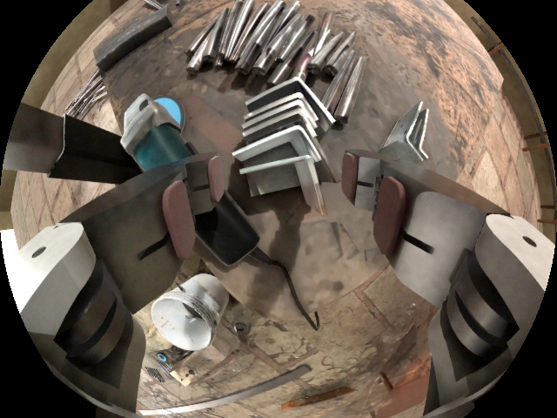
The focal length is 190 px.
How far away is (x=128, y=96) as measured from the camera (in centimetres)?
25.3

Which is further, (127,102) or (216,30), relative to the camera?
(127,102)

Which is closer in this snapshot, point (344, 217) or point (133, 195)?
point (133, 195)

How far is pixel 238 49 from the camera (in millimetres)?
223

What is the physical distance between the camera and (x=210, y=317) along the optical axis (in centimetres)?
70.5

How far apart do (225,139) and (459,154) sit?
440 millimetres

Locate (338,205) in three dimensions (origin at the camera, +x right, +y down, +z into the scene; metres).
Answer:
(0.084, -0.004, 0.258)

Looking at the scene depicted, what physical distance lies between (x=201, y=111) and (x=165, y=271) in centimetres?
27.3

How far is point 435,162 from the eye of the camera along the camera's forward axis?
0.834ft

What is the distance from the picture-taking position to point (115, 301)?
32 mm

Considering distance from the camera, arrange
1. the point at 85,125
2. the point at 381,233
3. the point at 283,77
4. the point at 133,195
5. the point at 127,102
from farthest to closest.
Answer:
the point at 85,125, the point at 127,102, the point at 283,77, the point at 381,233, the point at 133,195

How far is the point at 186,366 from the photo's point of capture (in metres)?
0.942

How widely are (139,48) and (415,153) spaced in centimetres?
57.8

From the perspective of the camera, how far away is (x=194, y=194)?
10.9cm

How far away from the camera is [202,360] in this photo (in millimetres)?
939

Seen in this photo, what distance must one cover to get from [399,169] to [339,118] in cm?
20.7

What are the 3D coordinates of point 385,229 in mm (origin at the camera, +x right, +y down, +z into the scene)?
(42, 8, 67)
